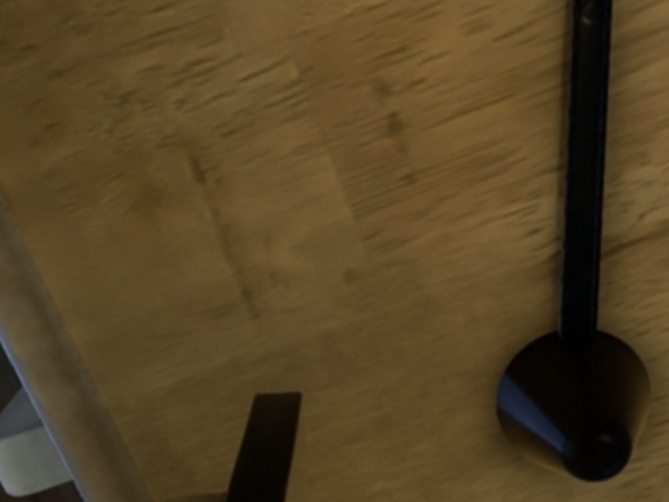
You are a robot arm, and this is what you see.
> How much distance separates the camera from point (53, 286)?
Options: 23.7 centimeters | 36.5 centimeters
23.7 centimeters
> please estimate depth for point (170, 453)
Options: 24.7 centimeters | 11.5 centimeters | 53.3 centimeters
24.7 centimeters
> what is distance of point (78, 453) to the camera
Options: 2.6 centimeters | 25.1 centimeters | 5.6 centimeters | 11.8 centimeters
25.1 centimeters
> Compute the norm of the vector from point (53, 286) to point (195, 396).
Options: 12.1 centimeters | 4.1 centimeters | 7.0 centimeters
4.1 centimeters
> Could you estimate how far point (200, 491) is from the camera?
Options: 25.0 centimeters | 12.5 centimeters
25.0 centimeters
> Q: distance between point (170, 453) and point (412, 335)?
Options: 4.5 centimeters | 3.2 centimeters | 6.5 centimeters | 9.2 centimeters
6.5 centimeters
